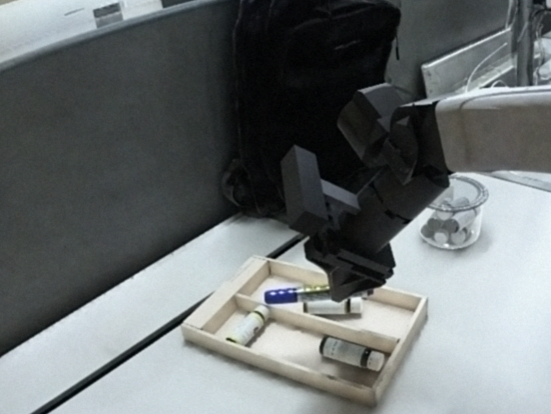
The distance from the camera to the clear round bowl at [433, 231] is 78.2cm.
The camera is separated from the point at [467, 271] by 72.6cm.
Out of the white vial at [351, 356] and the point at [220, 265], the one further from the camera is the point at [220, 265].
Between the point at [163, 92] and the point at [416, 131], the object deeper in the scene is the point at [163, 92].
